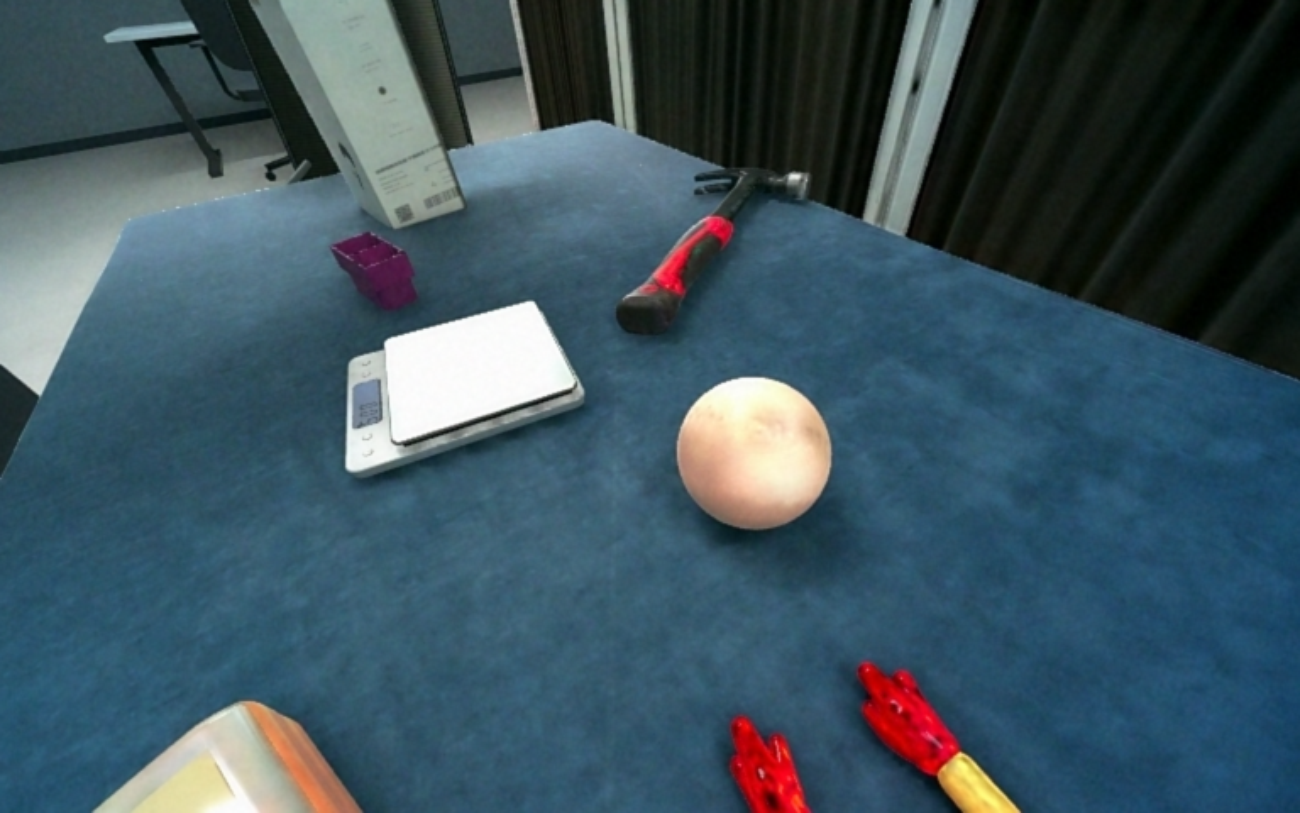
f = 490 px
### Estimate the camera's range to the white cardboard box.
18.0 in

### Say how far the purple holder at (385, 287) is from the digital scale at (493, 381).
5.9 in

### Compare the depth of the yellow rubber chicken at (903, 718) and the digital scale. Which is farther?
the digital scale

